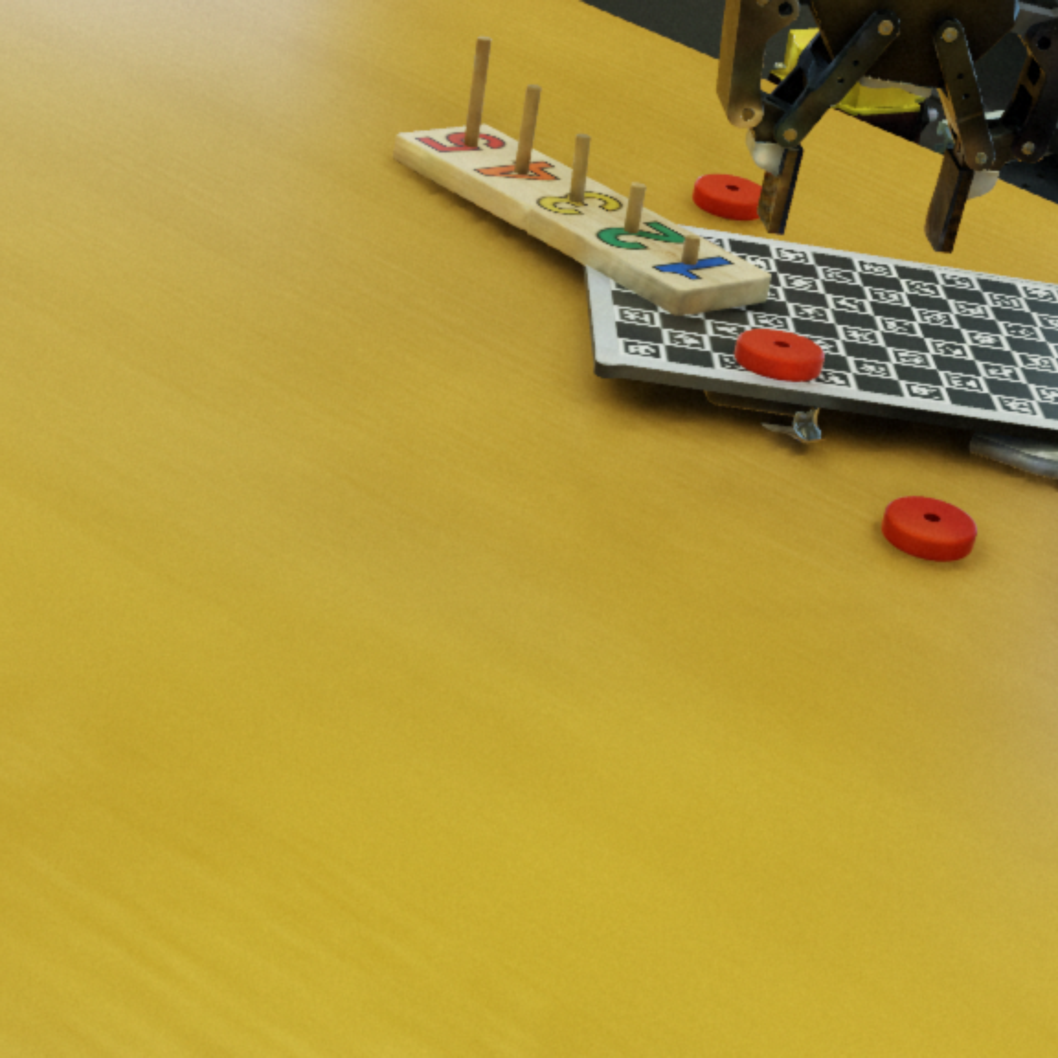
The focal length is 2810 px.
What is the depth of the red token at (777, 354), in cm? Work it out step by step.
Physical size ≈ 3.7 cm
Endpoints: (735, 346), (822, 363)
Size in the image = √((822 - 735)² + (363 - 346)²) = 89 px
Depth = focal length × physical size / size in the image = 2810 × 3.7 / 89 = 116.8 cm
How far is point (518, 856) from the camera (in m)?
0.861
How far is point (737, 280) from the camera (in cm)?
121.6
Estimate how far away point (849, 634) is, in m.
1.022
